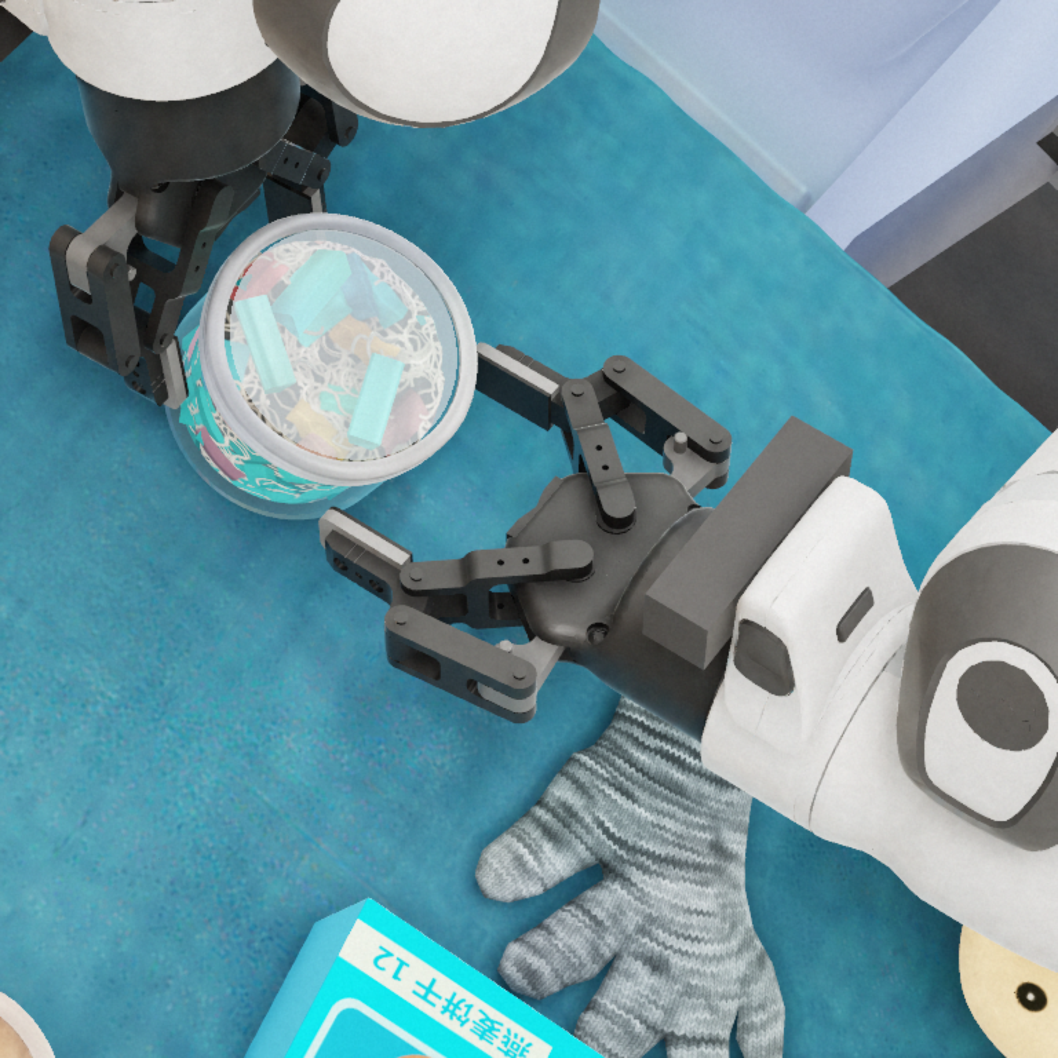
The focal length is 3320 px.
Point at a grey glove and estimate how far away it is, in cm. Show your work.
Pixel: (659, 785)
Edge pixels: (599, 737), (646, 1052)
Size in pixels = √((646 - 599)² + (1052 - 737)²) = 318 px
True size ≈ 12.1 cm
Distance from the camera = focal length × true size / size in pixels = 3320 × 12.1 / 318 = 126.3 cm
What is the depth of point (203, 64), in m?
1.07
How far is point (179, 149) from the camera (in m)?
1.11
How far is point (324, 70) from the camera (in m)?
0.96
